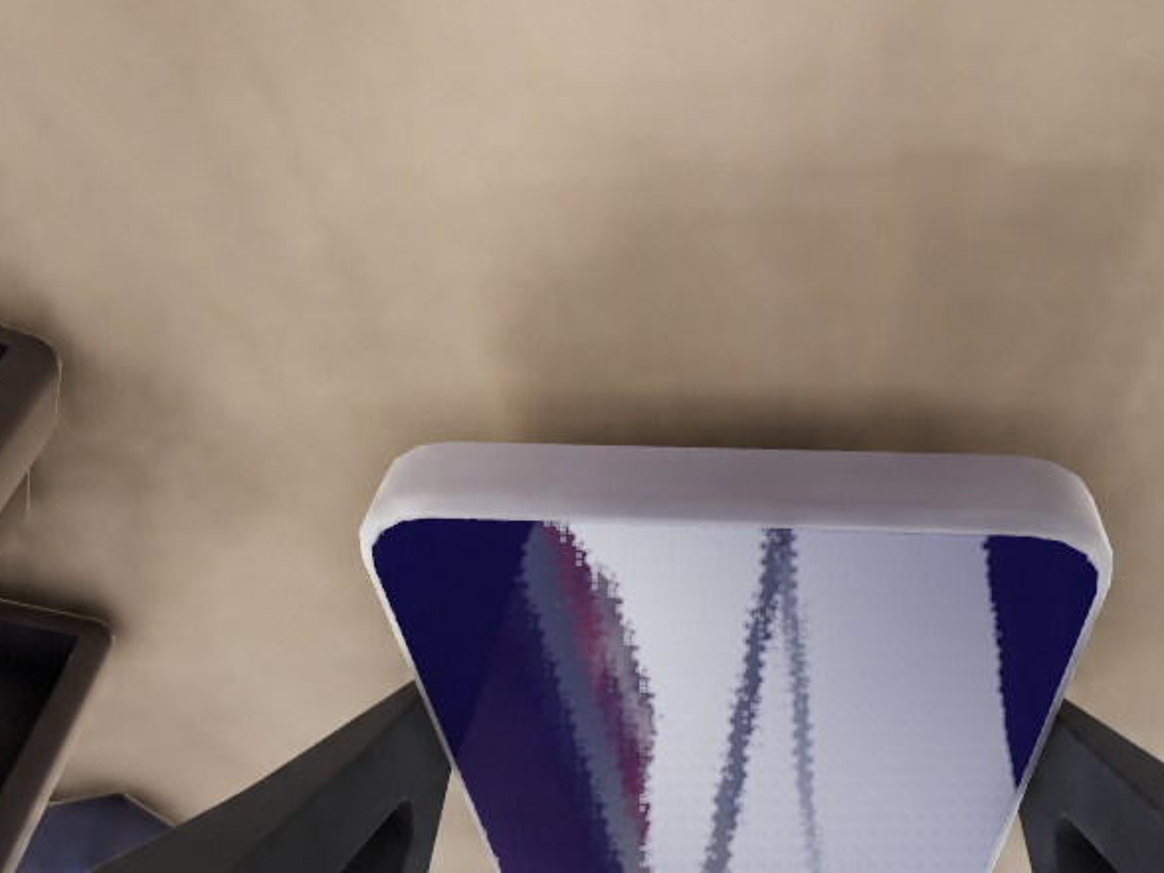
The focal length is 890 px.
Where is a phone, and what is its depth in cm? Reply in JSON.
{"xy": [523, 592], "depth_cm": 8.9}
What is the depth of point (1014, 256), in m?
0.081
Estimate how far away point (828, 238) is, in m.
0.081
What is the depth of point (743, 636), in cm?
9.1
